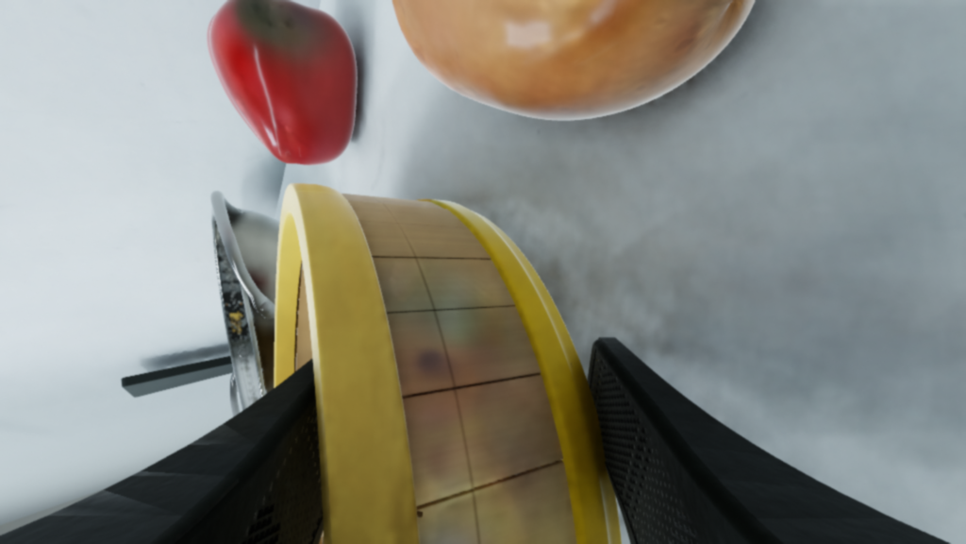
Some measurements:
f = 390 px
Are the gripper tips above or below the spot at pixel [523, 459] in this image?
above
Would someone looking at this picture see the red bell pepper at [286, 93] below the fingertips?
no
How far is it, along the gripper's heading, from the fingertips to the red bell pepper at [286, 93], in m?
0.149
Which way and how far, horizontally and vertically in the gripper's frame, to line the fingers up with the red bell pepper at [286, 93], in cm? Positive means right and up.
[-10.7, 6.7]
